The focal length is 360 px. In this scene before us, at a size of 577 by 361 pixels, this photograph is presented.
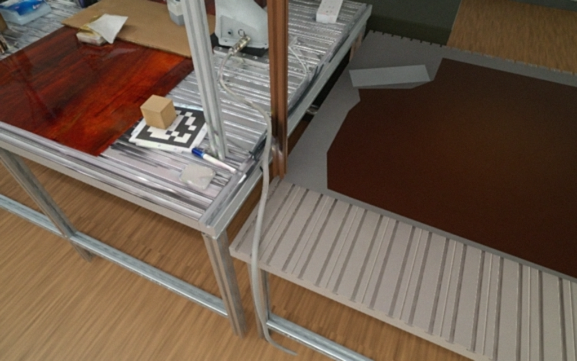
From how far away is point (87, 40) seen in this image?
1.223 meters

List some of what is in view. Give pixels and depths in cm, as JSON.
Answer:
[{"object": "marker board", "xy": [188, 134], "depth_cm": 93.1}, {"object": "pen", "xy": [232, 170], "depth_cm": 83.8}, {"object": "white power strip", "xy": [333, 8], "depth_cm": 137.8}, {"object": "small block", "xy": [157, 113], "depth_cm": 90.0}]

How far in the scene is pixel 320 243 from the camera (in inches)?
33.03

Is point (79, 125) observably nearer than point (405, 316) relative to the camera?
No

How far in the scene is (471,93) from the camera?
1.240m

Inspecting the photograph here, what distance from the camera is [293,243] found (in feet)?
2.748

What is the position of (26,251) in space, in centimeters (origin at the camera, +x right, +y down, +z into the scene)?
(-113.2, 30.8, 154.9)

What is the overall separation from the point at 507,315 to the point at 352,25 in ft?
3.621

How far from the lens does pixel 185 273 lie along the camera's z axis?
1489mm

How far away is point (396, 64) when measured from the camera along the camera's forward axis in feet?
4.462

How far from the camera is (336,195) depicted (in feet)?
3.065

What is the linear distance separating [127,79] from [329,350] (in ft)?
3.437

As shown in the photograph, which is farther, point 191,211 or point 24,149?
point 24,149

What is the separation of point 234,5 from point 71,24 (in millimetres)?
662

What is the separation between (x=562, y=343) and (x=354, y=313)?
2.491ft

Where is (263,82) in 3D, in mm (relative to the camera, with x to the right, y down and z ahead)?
(-75, -302, 1100)

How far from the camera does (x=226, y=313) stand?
3.902 ft

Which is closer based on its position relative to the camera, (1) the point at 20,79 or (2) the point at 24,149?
(2) the point at 24,149
